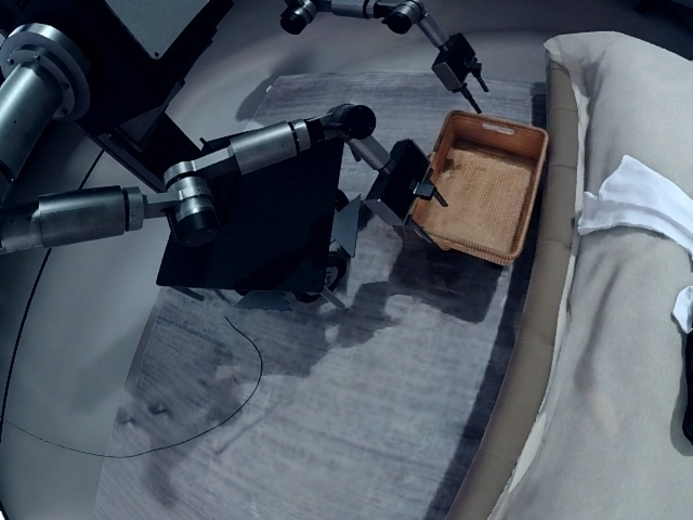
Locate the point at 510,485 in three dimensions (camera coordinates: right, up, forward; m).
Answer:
(0.309, -0.426, 0.467)

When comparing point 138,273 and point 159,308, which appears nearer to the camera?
point 159,308

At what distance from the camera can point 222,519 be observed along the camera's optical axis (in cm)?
80.5

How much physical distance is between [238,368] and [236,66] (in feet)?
6.158

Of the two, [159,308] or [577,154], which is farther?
[159,308]

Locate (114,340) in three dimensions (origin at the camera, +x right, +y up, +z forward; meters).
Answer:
(-1.081, -0.375, 1.241)

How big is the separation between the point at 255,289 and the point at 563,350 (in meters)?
0.648

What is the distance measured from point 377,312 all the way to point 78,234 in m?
0.789

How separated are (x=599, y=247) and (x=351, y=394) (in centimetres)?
72.5

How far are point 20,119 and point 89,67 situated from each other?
96 mm

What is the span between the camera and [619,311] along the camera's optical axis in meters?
0.395

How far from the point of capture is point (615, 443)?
31.2 cm

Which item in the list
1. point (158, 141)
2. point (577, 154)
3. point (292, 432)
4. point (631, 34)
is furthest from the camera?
point (631, 34)

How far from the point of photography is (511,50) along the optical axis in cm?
123.7

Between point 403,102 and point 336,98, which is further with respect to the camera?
point 336,98

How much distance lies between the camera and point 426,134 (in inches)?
45.38

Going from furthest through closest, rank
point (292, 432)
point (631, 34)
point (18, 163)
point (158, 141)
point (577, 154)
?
point (631, 34) > point (292, 432) > point (577, 154) > point (158, 141) > point (18, 163)

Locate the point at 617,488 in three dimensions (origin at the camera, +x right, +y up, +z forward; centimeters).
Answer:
(38.8, -32.6, 27.5)

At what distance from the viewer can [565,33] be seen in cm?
120.4

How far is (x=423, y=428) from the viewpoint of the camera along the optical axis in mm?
785

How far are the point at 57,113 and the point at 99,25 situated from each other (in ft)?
0.420

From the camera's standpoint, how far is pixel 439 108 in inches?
46.76

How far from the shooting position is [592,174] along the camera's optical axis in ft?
1.972
